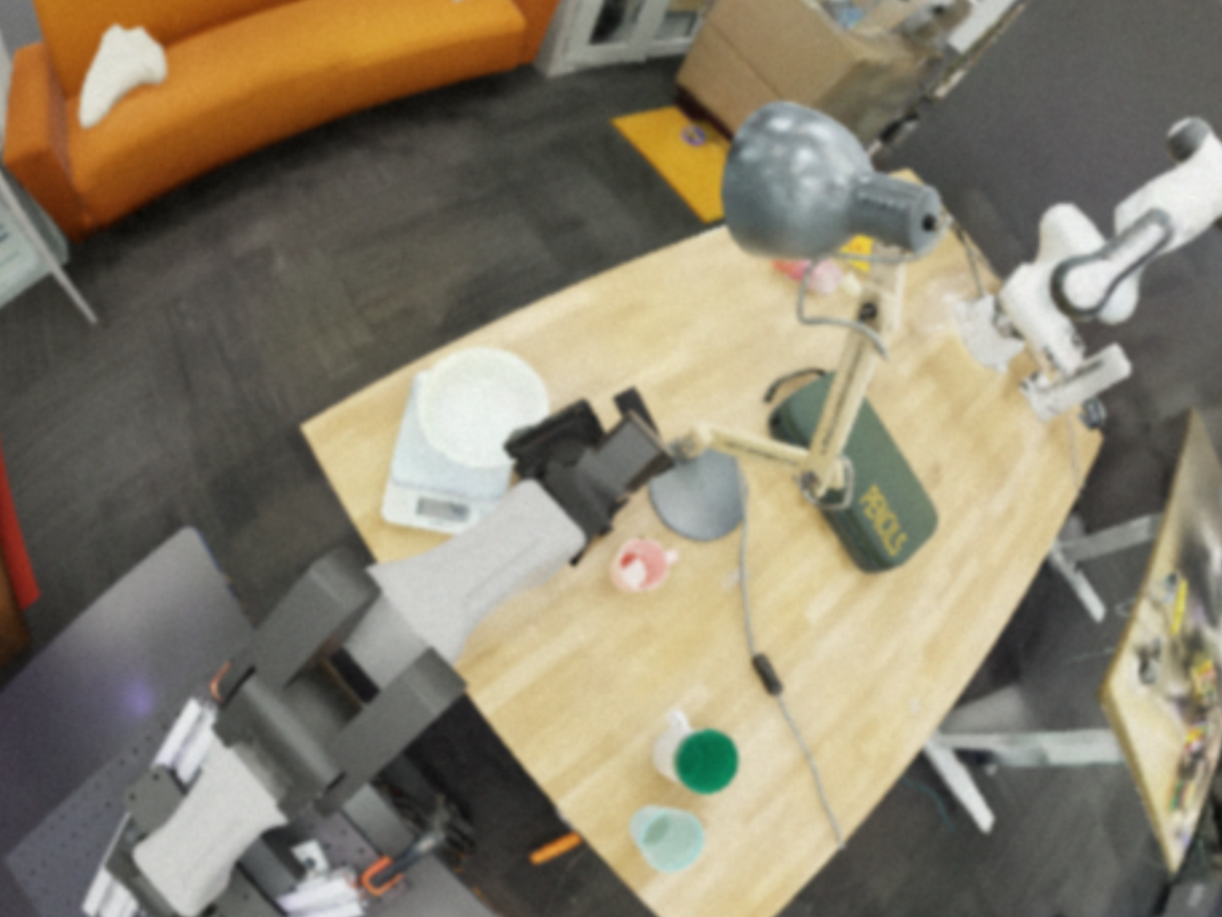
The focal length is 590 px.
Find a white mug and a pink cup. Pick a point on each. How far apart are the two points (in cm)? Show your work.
White mug: pixel (700, 768), depth ≈ 68.8 cm
Pink cup: pixel (641, 567), depth ≈ 74.5 cm
Gap across the image ≈ 26.1 cm
Depth gap = 74.5 - 68.8 = 5.7 cm
Distance = sqrt(gap across the image^2 + depth gap^2) = sqrt(26.1^2 + 5.7^2) = 26.7 cm
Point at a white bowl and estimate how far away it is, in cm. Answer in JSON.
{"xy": [451, 414], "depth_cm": 70.3}
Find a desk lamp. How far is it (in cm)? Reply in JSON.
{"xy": [824, 194], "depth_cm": 41.5}
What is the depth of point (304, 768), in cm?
23.5
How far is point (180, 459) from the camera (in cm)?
118.3
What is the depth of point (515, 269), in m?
1.67
